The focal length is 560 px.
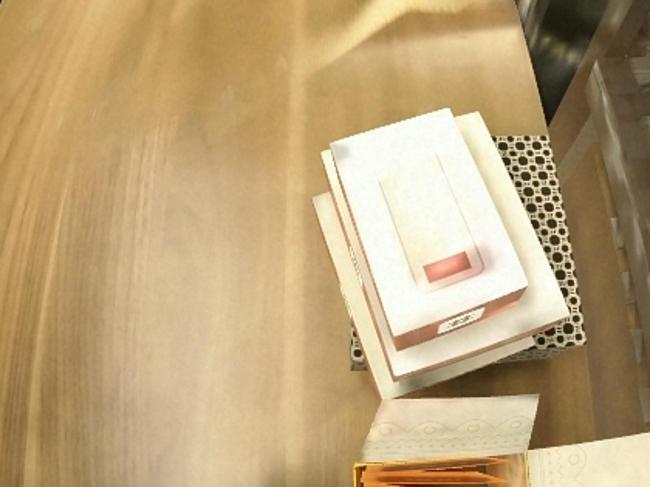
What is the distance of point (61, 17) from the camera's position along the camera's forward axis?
409mm

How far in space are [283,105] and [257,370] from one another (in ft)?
0.562

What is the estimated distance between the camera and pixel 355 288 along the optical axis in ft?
0.740

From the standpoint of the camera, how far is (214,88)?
369mm

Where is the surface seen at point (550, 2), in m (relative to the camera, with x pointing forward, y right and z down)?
(0.353, 0.163, -0.173)

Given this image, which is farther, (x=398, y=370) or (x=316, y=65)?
(x=316, y=65)

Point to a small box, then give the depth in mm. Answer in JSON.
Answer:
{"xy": [420, 243], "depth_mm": 177}

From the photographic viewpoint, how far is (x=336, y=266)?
0.752ft

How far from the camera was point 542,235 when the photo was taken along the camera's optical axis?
0.829ft

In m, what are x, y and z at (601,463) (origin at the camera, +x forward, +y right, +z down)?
(0.183, 0.102, 0.086)

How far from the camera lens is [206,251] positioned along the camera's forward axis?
328 millimetres

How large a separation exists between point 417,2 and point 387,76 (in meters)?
0.075

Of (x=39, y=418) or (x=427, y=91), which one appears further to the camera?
(x=427, y=91)

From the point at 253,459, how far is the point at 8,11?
1.407 feet

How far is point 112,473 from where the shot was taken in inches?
11.26

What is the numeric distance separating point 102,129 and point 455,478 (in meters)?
0.312

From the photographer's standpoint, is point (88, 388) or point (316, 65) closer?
point (88, 388)

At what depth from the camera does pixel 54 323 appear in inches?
12.54
